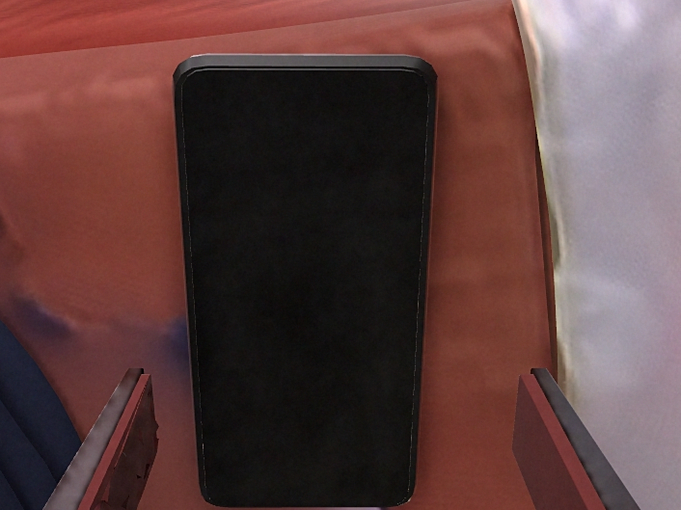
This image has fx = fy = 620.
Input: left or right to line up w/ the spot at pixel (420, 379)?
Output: right
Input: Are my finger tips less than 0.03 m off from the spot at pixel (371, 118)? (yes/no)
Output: no
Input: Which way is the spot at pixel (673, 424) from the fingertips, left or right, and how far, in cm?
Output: right 10.0
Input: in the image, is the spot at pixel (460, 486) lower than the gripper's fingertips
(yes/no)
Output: yes
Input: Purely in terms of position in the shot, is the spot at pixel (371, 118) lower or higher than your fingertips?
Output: higher
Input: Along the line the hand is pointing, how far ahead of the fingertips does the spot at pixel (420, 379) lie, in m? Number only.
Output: 0.031
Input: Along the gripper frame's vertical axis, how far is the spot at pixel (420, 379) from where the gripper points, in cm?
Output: down 1.3
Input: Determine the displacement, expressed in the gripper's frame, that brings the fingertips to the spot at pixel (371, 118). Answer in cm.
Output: right 0.9, up 6.3 and forward 3.1
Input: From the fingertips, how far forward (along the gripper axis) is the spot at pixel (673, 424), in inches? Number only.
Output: 1.2
